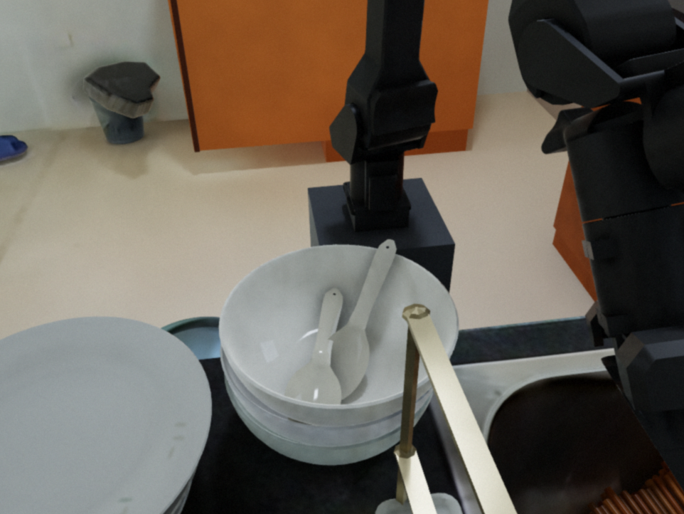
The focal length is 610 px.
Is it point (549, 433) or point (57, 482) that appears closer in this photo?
point (57, 482)

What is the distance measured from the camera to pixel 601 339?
1.320ft

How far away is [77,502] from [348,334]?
195 millimetres

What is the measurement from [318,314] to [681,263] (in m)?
0.246

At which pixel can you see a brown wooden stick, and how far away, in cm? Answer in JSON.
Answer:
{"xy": [618, 505], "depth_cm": 51.3}

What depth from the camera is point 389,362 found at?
43.1cm

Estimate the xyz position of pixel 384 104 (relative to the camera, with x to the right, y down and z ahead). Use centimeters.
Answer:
(3.8, -13.6, 54.5)

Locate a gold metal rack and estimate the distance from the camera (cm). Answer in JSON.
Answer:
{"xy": [482, 477], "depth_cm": 21.5}

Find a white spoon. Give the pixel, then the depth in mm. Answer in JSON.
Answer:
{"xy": [354, 337], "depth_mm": 426}

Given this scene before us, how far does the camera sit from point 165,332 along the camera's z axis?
438mm

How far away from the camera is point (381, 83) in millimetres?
545

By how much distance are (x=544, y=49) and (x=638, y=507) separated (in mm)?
392

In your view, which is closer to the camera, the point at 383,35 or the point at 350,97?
the point at 383,35

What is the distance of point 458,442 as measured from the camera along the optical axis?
227 mm

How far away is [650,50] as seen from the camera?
32.3 cm

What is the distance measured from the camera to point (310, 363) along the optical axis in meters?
0.407

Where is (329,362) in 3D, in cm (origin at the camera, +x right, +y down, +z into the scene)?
(-0.8, 7.0, 40.9)

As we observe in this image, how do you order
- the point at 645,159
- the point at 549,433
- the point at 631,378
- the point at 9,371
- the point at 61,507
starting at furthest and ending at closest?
1. the point at 549,433
2. the point at 9,371
3. the point at 61,507
4. the point at 645,159
5. the point at 631,378

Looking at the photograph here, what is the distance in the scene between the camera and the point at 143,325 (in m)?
0.444

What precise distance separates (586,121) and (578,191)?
3.8cm
